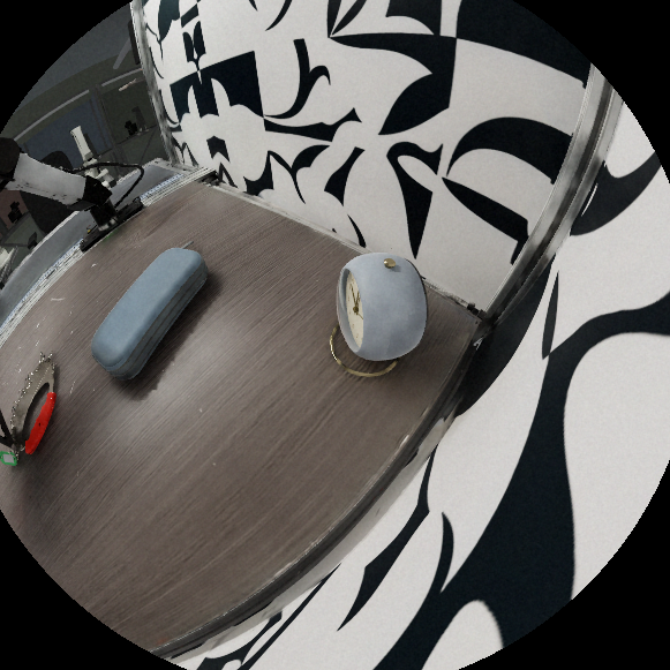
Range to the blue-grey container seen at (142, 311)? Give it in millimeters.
About 232 mm.
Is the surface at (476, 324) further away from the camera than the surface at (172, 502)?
yes
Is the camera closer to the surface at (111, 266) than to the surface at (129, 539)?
no
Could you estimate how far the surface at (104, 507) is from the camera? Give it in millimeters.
The camera is 148 mm from the surface at (104, 507).
